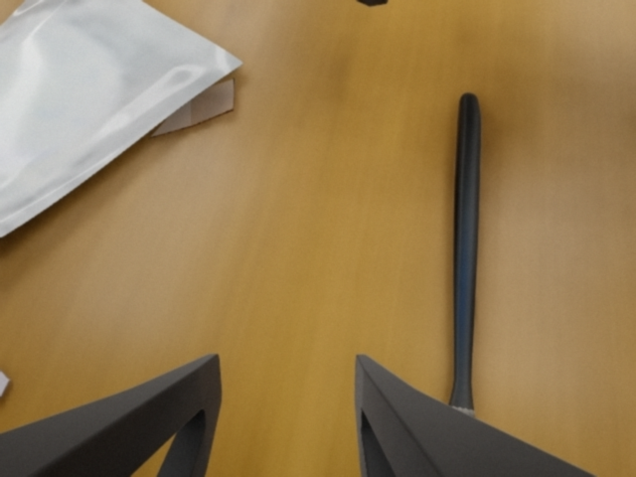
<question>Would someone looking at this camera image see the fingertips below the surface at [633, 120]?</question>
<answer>Yes.</answer>
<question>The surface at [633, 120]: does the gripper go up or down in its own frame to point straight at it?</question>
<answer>Move the gripper up.</answer>
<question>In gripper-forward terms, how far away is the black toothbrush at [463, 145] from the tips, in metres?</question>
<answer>Around 0.103 m to go.</answer>
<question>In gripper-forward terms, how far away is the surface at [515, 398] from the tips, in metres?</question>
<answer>Around 0.041 m to go.</answer>
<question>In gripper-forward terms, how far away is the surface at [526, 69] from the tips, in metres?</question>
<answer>Around 0.147 m to go.</answer>
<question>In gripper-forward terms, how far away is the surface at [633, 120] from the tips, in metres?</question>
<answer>Around 0.124 m to go.</answer>
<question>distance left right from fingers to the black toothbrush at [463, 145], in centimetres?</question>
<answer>For the black toothbrush at [463, 145]: 8.0 cm right.</answer>
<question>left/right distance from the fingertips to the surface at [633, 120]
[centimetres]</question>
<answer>That's 17.7 cm right.</answer>
